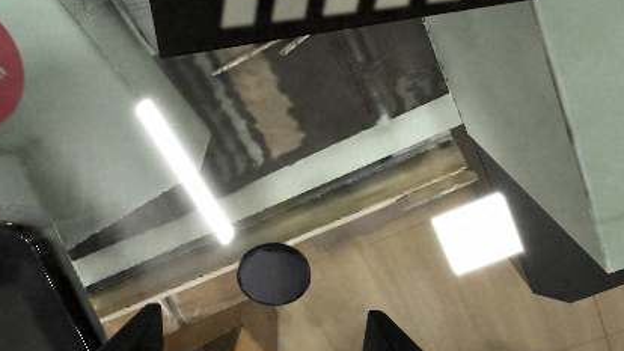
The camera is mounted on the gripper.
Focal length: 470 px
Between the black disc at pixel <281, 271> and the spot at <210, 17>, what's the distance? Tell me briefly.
Looks like 72 mm.
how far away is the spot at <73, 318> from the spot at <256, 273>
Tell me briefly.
It's about 50 mm.
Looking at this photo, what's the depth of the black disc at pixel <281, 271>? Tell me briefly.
About 127 mm.
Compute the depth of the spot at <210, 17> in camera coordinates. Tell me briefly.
I'd say 79 mm.
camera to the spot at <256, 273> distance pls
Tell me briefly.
Depth: 127 mm.
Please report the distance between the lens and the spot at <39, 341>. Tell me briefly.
Maybe 124 mm.
